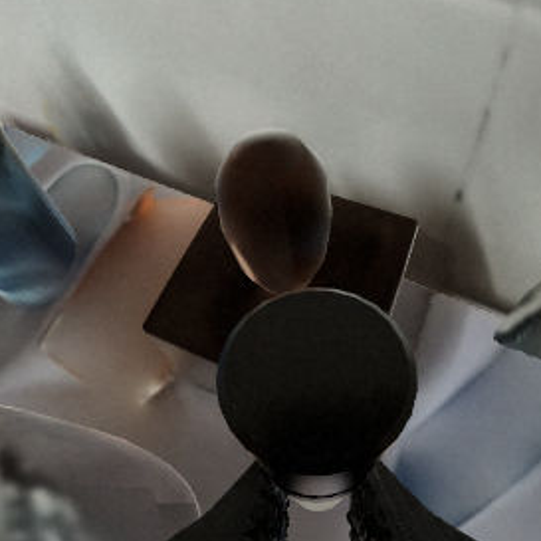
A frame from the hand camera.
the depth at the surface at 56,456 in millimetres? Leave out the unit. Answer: 91
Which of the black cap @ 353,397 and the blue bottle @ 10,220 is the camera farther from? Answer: blue bottle
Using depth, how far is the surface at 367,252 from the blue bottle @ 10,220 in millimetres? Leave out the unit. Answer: 140
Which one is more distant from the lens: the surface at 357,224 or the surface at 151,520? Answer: surface at 357,224
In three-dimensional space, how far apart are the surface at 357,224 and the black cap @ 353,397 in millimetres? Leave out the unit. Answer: 105
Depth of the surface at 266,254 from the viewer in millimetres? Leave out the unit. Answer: 97
